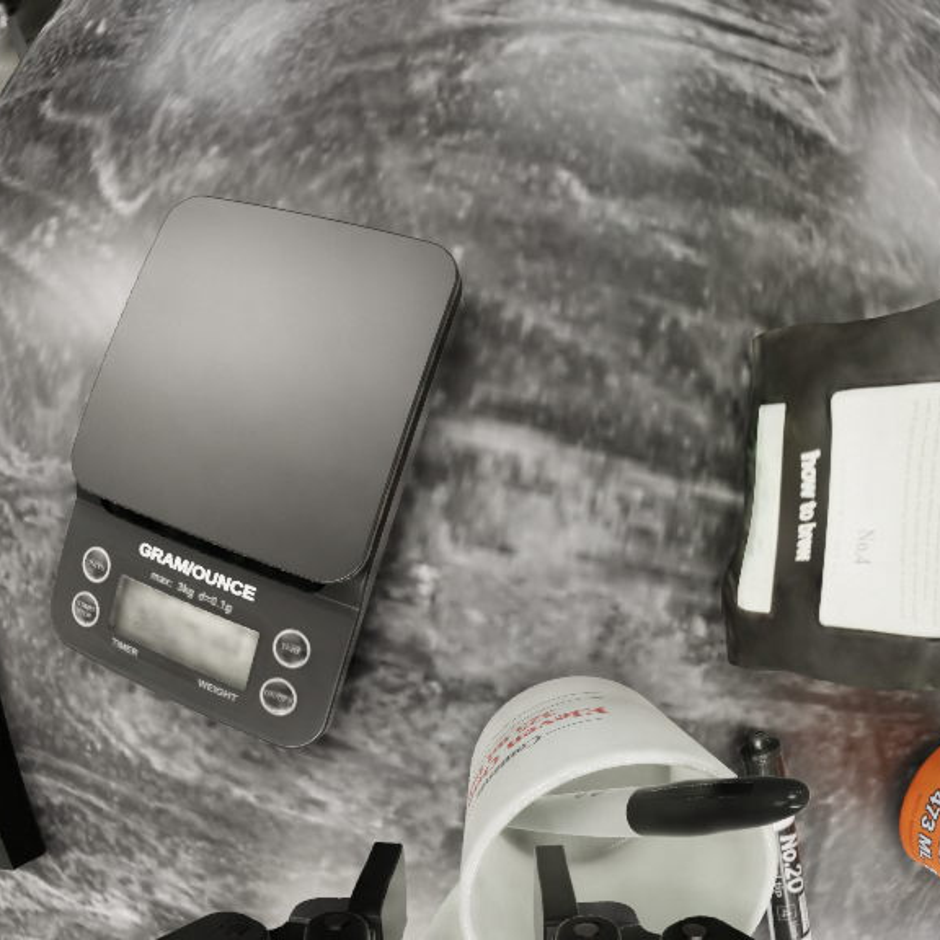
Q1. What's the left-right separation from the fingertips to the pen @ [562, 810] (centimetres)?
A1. Taken left-right from the claw, the pen @ [562, 810] is located 2.7 centimetres right.

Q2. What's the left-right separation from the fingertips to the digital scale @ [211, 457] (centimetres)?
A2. Taken left-right from the claw, the digital scale @ [211, 457] is located 9.2 centimetres left.

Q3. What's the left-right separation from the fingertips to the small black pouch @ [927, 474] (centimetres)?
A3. Taken left-right from the claw, the small black pouch @ [927, 474] is located 14.1 centimetres right.

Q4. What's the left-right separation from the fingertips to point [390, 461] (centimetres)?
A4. Taken left-right from the claw, point [390, 461] is located 2.7 centimetres left.

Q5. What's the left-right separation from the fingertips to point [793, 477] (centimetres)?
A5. Taken left-right from the claw, point [793, 477] is located 11.0 centimetres right.

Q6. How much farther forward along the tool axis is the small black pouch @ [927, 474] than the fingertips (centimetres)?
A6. The remaining forward travel before the fingers are even with the small black pouch @ [927, 474] is 0.9 centimetres.

